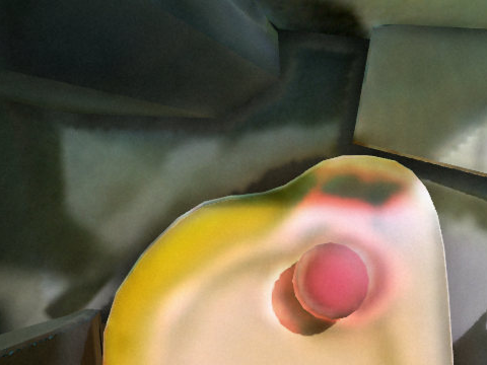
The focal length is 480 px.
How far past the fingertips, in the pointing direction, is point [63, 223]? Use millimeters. Something like 13mm.
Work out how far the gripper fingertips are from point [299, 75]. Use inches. About 2.2in from point [299, 75].
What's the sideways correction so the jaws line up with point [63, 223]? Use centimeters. Should be 5.2cm left.
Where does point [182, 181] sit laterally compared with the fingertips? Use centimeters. Approximately 2.8cm left.
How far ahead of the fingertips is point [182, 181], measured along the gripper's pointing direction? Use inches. Around 0.7in forward.
